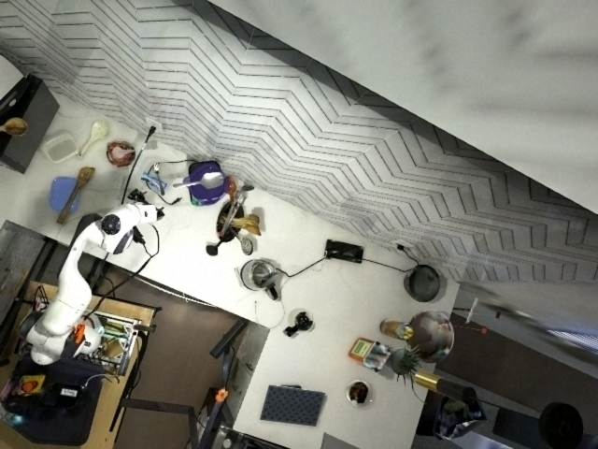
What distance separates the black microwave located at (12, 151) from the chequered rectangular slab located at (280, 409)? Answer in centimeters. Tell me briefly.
Around 167 centimeters.
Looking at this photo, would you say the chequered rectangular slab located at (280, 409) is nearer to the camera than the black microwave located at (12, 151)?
No
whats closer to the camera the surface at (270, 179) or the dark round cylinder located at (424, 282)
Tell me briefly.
That would be the surface at (270, 179).
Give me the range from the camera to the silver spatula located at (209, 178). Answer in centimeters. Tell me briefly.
Its depth is about 207 centimeters.
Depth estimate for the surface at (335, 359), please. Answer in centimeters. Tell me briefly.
That's 239 centimeters.
